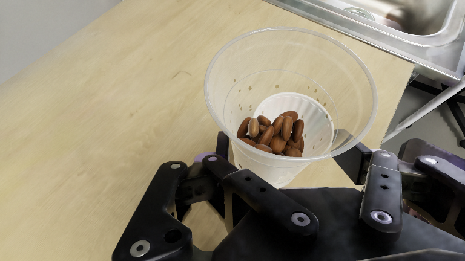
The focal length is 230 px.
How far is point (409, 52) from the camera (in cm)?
49.9
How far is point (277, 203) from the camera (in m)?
0.079
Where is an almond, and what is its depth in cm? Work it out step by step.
Location: (279, 138)
Endpoints: (268, 127), (288, 138)
Apparent size = sqrt((288 - 268)^2 + (138 - 127)^2) = 23 px
Real size ≈ 1.9 cm
Depth = focal length * real size / apparent size = 230 * 1.9 / 23 = 19.0 cm
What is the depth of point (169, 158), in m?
0.377
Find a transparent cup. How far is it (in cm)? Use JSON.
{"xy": [319, 89], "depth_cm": 17.6}
